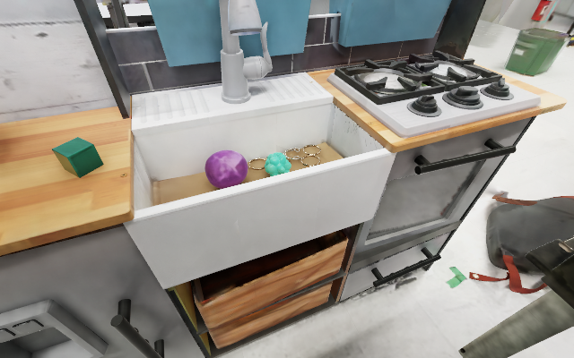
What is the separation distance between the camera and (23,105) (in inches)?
15.13

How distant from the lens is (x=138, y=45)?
419 mm

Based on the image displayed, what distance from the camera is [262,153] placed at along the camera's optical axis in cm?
50.2

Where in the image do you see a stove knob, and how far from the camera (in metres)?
(426, 101), 0.399 metres

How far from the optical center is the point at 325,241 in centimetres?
63.5

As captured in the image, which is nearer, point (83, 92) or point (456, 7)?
point (83, 92)

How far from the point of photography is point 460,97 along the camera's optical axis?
0.421 metres

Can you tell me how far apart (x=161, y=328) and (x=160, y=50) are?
45.4 centimetres

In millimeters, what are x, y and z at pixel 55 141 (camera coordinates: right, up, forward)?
(-304, 49, 355)

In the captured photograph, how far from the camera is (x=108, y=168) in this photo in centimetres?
31.7

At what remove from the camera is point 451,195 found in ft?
1.989

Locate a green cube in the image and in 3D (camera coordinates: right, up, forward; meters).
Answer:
[82, 156], at (-0.224, 0.025, 0.297)

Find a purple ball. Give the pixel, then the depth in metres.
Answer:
[217, 168], 0.402 metres

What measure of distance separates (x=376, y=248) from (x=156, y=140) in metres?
0.508

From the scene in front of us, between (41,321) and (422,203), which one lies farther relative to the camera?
(422,203)

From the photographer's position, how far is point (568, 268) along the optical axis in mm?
124

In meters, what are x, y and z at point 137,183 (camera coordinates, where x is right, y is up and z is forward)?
(-0.187, -0.005, 0.340)

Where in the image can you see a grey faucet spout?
(246, 22)

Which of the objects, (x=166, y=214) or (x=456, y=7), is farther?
(x=456, y=7)

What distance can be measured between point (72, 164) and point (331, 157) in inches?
14.83
